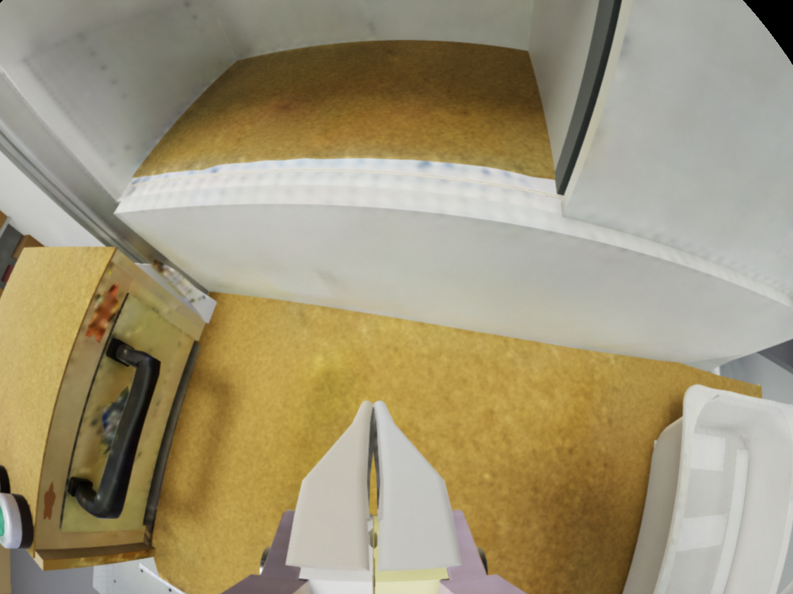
How far would the fingers have to move in a straight line to touch the drawer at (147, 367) in cm?
34.8

Could you work out how far sideways the hand has to go to line up with the spot at (604, 441) in cm? Count left as positive.
-30.3

The spot at (620, 102), relative to the gripper: left side or right side?
right

how far r the fingers from the spot at (378, 113)
Use cm.
31.9

How far must the end effector move forward until its tips are level with the spot at (620, 102) in cm?
4.5

What up/down adjustment of the end effector, in its own frame, centers it on the spot at (604, 441) in cm? Use signs: + is up.
-15.2

Point the gripper at the spot at (620, 102): going by the camera picture, up or down?
up

